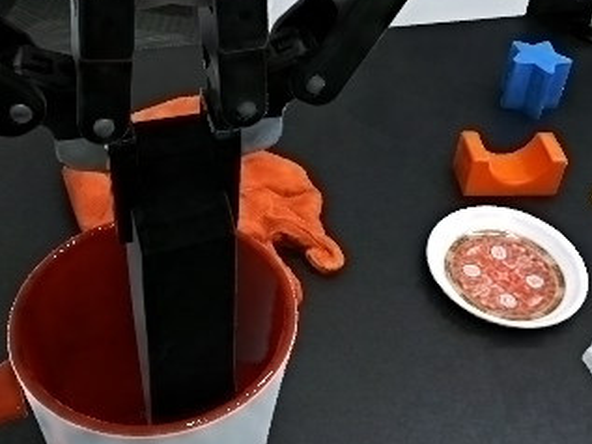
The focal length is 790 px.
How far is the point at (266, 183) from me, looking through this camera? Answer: 46.7 cm.
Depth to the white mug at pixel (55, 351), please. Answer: 28.9 cm.
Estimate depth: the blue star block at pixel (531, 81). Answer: 53.4 cm.
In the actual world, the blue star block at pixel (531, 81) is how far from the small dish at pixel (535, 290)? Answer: 17.7 cm.
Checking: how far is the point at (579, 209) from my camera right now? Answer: 48.0 cm.
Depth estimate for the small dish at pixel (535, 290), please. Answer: 42.4 cm.
